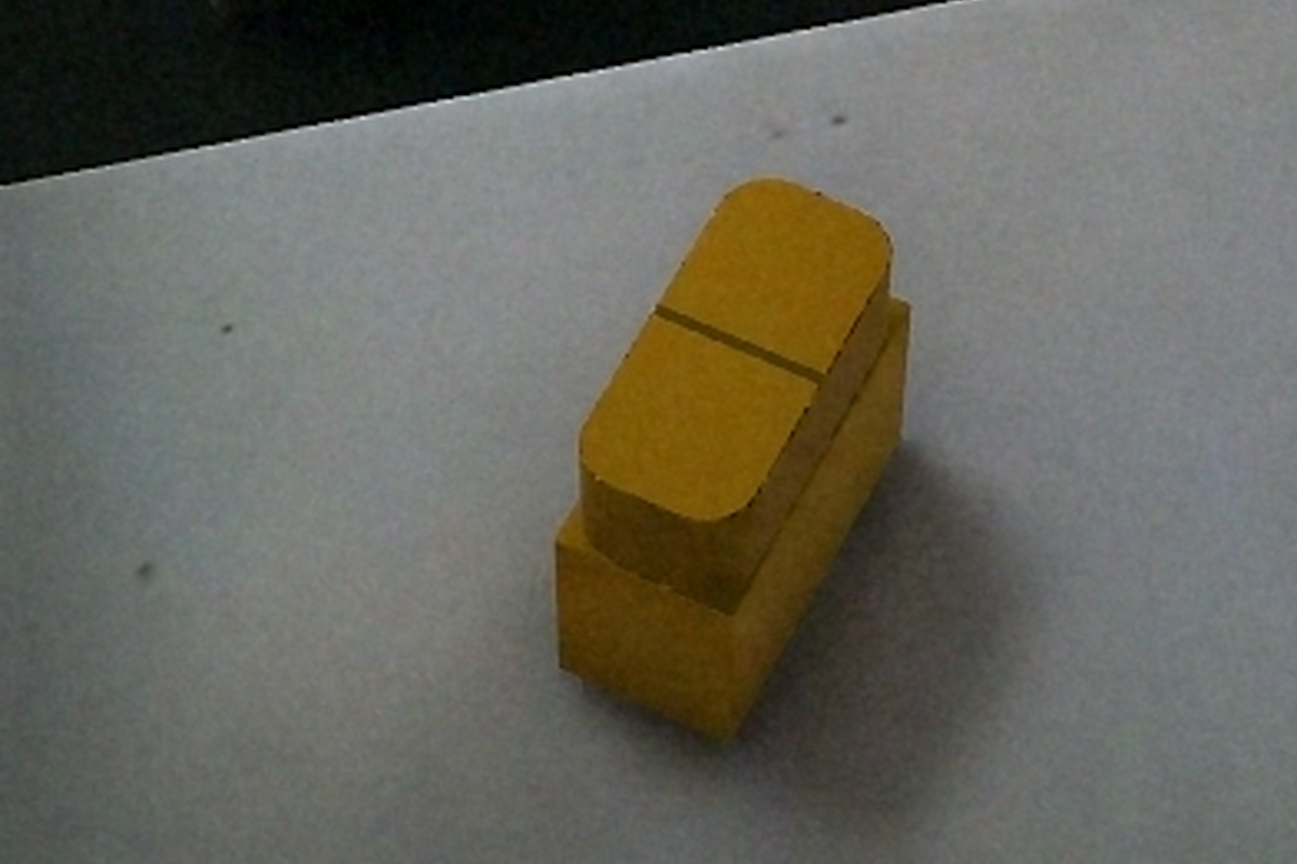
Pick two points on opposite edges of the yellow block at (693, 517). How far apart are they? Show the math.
Actual size ≈ 8.3 cm
Opposite edges: (600, 685), (864, 211)
Size in pixels = sqrt((864 - 600)^2 + (685 - 211)^2) = 543 px
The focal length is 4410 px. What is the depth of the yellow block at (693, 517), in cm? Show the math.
Depth = focal length * actual size / size in pixels = 4410 * 8.3 / 543 = 67.4 cm
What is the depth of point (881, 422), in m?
0.680
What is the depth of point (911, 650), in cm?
67.5
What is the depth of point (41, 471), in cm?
69.0
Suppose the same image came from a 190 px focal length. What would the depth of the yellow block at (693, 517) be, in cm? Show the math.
Depth = focal length * actual size / size in pixels = 190 * 8.3 / 543 = 2.9 cm
